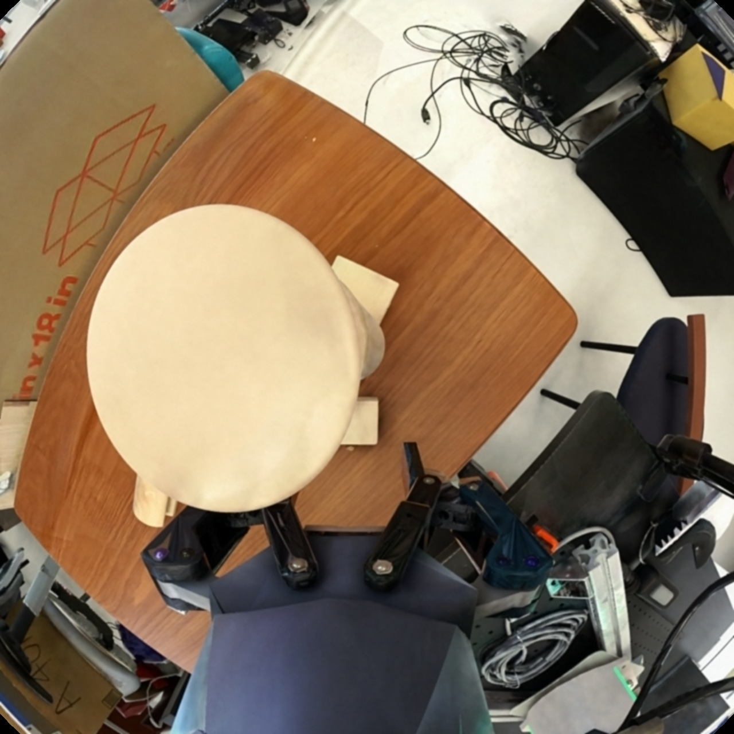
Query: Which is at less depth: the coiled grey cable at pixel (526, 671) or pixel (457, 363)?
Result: pixel (457, 363)
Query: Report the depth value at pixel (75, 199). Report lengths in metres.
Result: 0.186
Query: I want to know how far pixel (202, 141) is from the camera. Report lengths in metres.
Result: 0.216
